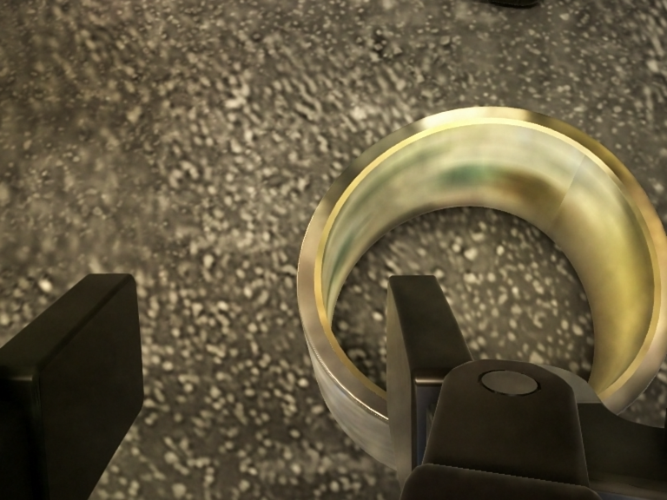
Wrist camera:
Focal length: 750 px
Question: Which way should the end effector shift to line up with pixel (x=606, y=215), left or right?
Answer: Right.

Question: Compute the x-y correction (tool frame, no approach) needed to point the gripper at pixel (x=522, y=182).
Answer: Right 6.2 centimetres; up 0.8 centimetres.

Question: How far from the camera would you say pixel (x=522, y=182) is?
Answer: ~20.6 centimetres.

Question: Pixel (x=182, y=121) — left of the gripper or not? True or false?
Answer: True.

Question: Along the gripper's pointing direction, how far is the fingertip plane from pixel (x=606, y=215)?
Answer: ~7.5 centimetres.

